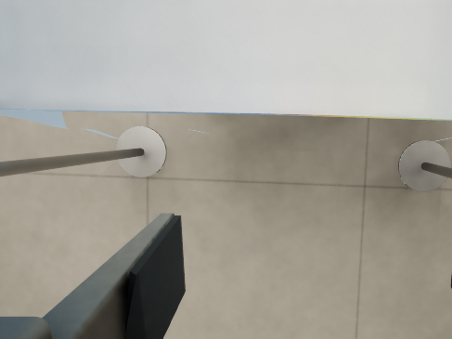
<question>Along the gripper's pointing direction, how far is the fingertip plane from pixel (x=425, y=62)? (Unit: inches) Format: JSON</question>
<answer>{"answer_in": 14.4}</answer>
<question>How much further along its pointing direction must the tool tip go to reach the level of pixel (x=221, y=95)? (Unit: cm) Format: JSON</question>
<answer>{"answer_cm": 36.8}</answer>
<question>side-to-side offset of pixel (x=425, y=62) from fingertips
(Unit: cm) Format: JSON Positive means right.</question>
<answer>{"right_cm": 13.6}</answer>
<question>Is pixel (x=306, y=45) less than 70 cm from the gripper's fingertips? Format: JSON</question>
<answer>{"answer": true}</answer>
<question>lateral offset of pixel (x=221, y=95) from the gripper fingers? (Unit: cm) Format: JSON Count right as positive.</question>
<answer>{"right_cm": -8.1}</answer>
